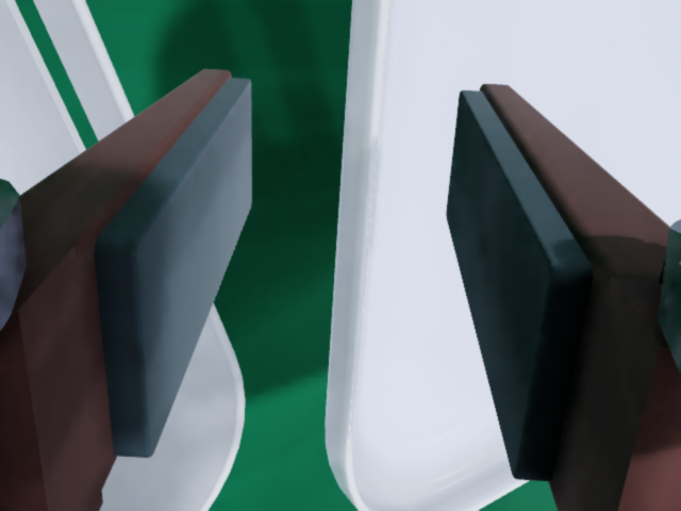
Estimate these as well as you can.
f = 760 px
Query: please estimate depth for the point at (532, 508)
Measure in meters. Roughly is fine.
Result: Roughly 0.77 m.
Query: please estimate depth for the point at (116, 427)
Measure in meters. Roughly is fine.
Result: Roughly 0.06 m.
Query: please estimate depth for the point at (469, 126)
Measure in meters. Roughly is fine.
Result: Roughly 0.10 m.
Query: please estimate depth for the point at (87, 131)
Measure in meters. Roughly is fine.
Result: Roughly 0.36 m.
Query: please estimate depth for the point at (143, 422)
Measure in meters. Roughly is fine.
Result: Roughly 0.06 m.
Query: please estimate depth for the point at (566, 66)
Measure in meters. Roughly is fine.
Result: Roughly 0.18 m.
